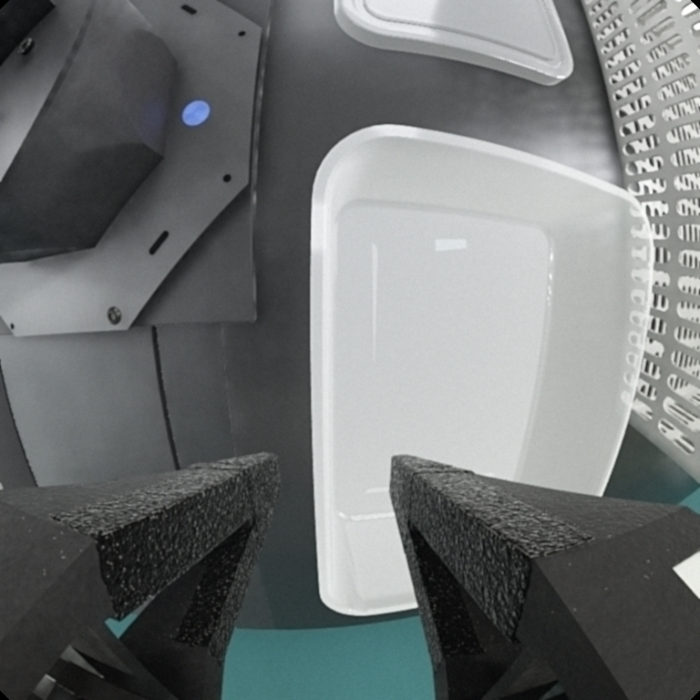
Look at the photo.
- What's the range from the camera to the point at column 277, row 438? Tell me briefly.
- Somewhere near 16.8 centimetres.
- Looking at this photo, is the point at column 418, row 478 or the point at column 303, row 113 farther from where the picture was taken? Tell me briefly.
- The point at column 303, row 113, it's more distant.
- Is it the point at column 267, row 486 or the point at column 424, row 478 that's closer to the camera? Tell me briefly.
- Looks like the point at column 424, row 478.
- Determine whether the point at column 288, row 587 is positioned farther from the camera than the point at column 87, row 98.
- yes
